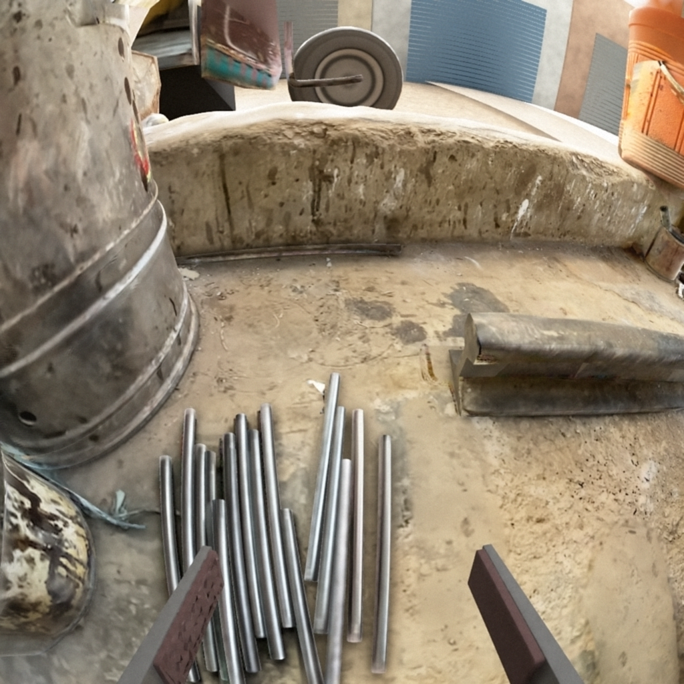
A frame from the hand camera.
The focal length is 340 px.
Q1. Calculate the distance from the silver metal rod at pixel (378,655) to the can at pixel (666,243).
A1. ~41.5in

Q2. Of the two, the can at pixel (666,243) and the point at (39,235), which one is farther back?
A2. the can at pixel (666,243)

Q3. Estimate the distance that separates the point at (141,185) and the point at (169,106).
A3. ~47.2in

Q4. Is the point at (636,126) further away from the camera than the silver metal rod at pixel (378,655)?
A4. yes

